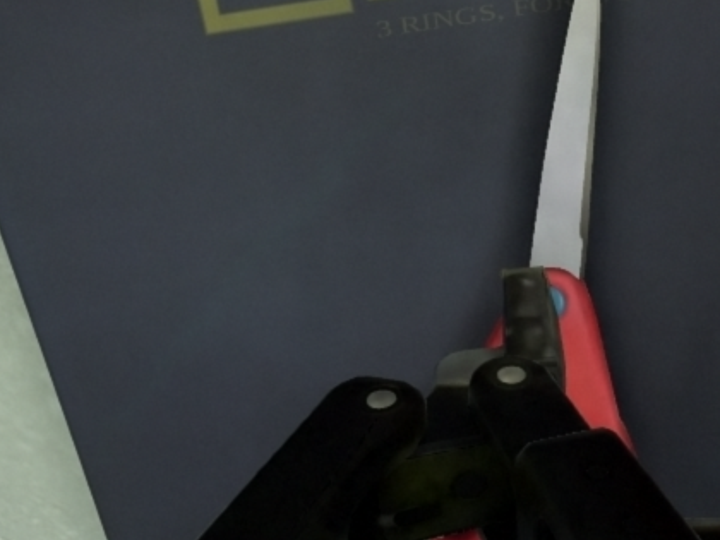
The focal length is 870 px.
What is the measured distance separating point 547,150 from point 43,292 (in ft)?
0.46

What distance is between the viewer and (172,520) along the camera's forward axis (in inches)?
10.76

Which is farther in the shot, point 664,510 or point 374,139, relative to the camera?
point 374,139

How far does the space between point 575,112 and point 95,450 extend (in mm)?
168

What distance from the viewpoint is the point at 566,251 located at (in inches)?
8.60

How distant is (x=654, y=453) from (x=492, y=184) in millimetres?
95

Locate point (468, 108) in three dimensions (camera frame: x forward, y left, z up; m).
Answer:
(0.216, -0.027, 0.040)

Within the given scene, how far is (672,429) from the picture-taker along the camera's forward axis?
0.24 metres

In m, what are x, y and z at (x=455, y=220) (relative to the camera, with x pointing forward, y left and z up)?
(0.227, -0.025, 0.013)

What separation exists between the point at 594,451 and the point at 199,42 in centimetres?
15.7

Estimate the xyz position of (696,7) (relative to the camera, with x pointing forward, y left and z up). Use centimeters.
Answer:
(20.1, -8.1, 6.3)

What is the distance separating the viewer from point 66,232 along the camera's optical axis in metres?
0.24

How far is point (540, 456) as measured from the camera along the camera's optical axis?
0.319 ft

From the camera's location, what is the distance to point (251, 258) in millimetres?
237

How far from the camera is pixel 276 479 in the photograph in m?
0.10

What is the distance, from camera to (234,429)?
25.9 cm

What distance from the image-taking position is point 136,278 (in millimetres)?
243

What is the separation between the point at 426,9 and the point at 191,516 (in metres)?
0.17

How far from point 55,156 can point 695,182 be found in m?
0.16
